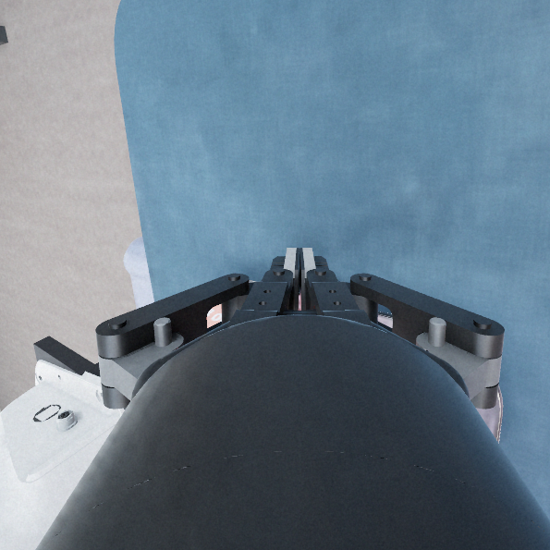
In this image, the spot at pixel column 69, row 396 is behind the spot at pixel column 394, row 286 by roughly 28.9 centimetres.
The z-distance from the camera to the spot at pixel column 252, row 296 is 12.4 centimetres.
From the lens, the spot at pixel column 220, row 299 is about 14.1 centimetres away.
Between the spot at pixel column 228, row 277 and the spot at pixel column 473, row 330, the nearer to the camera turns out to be the spot at pixel column 473, row 330.
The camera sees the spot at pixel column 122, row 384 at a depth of 11.4 centimetres.
